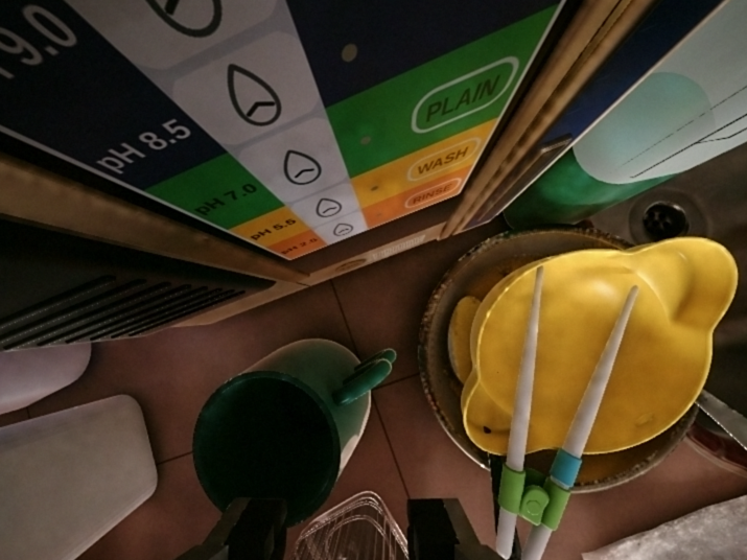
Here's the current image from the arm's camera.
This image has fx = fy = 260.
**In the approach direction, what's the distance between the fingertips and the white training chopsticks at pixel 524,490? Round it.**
The white training chopsticks at pixel 524,490 lies ahead of the gripper tips, along the gripper axis, by 6 centimeters.

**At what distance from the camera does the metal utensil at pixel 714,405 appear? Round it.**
The metal utensil at pixel 714,405 is at a depth of 14 centimeters.

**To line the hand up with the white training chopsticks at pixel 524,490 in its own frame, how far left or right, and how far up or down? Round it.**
To center the white training chopsticks at pixel 524,490 on the tool axis, the gripper moves 9 centimeters to the right and 3 centimeters down.

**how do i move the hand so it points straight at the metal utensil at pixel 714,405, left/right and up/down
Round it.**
The planar move that aligns the end effector with the metal utensil at pixel 714,405 is 20 centimeters to the right and 1 centimeter up.

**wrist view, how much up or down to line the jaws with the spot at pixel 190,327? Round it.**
The up/down move of the end effector in its own frame that lines it up with the spot at pixel 190,327 is 5 centimeters up.

